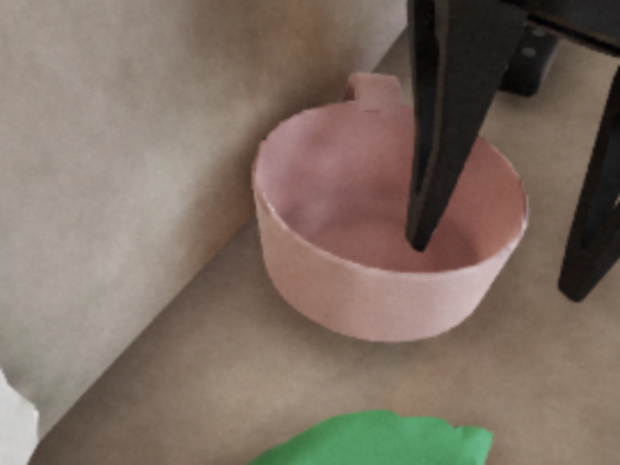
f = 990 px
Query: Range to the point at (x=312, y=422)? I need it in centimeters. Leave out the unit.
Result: 30
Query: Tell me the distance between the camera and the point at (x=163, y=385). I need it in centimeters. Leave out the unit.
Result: 31
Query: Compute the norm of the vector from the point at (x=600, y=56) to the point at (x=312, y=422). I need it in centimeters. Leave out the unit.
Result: 21
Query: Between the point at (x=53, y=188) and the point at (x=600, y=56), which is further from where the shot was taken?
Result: point at (x=600, y=56)
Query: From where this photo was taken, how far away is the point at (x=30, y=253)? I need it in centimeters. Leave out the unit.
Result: 26
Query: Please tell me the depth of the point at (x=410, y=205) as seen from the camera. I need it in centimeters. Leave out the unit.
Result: 29
